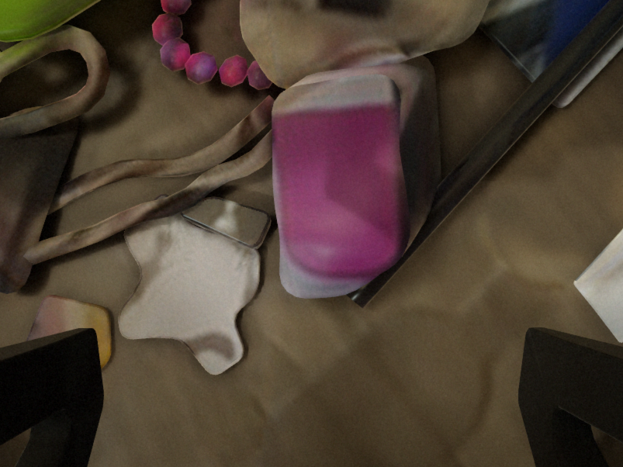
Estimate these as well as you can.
distance from the surface at <548, 8> to the pink bead bracelet seen at <206, 67>?
a: 1.7 in
b: 2.7 in
c: 4.1 in

c: 4.1 in

Depth estimate for the white paper strip seen at <621, 276>, please.
a: 3.6 in
b: 7.8 in

b: 7.8 in

How far away does the dark pen seen at <468, 171> sit from the point where this was shot?
a: 4.6 in
b: 7.5 in

b: 7.5 in

So how far away from us is the surface at <587, 145> in this picture?
a: 4.1 in
b: 15.4 in
c: 8.0 in
d: 29.7 in

c: 8.0 in

